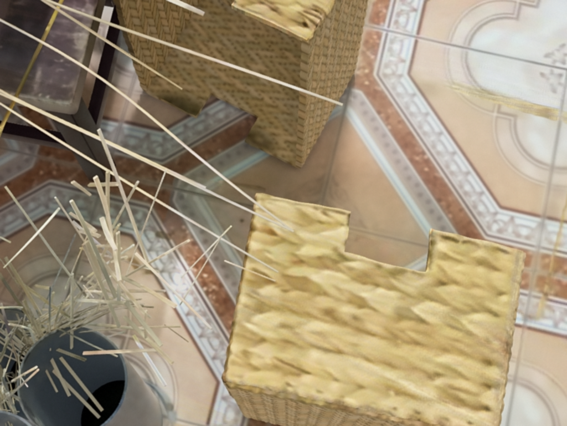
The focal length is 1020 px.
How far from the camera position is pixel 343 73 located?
1.347 m

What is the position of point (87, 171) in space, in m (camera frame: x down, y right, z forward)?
(-0.056, -0.264, 1.376)

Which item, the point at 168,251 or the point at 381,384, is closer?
the point at 168,251

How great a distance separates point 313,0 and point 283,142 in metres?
0.405

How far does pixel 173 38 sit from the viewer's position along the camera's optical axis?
144.2 centimetres

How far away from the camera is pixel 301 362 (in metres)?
0.944

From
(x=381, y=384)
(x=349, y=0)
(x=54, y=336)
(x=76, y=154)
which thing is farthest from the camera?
(x=76, y=154)

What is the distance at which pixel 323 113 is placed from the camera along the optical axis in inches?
53.68

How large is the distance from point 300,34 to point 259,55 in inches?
17.16

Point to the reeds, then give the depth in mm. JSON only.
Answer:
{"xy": [107, 224], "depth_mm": 801}

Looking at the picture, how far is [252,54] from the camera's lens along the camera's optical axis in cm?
145.8

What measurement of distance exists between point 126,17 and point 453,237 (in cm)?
51.0

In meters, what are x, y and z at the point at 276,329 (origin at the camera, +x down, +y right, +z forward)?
(0.108, -0.007, 0.953)

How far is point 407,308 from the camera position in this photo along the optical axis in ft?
3.133

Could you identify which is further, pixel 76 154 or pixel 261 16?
pixel 76 154

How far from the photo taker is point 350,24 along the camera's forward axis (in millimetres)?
1207

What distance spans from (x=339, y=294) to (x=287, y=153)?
487 mm

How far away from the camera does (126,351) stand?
3.015 feet
